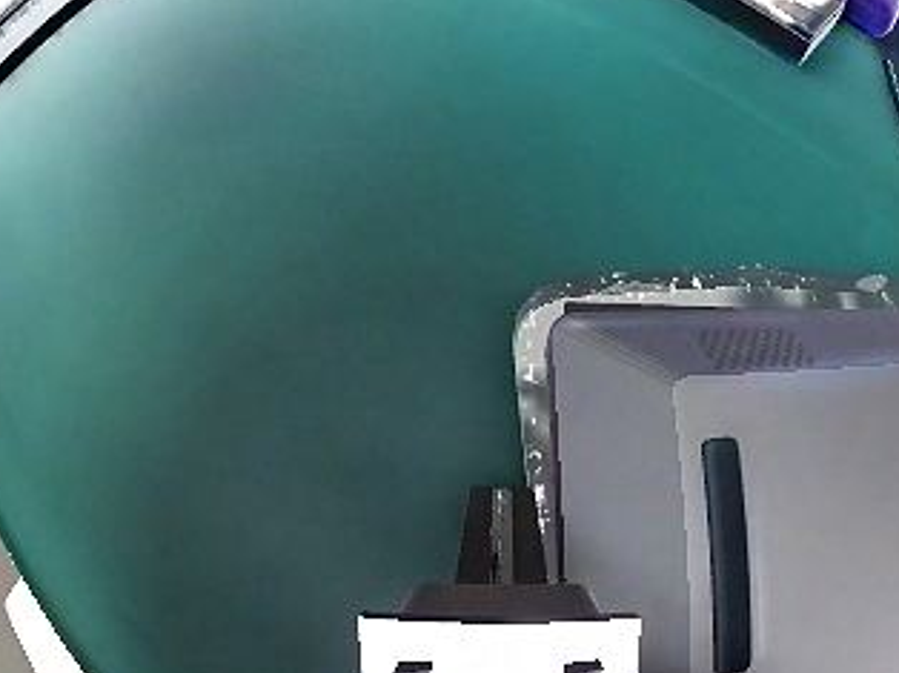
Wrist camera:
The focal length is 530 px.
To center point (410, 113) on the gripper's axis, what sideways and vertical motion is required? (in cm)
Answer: Left: 4.1 cm, then up: 13.1 cm.
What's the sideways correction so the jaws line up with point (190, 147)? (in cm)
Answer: Left: 15.3 cm.
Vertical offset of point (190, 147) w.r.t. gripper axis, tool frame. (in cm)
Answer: Up: 12.6 cm.
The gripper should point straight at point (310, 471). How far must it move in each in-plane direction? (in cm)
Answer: Left: 6.5 cm, then up: 0.6 cm.
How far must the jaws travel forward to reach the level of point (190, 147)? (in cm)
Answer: 10.6 cm.
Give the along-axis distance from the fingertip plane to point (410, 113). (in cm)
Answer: 11.1 cm.
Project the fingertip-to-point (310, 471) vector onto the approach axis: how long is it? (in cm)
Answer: 2.0 cm.
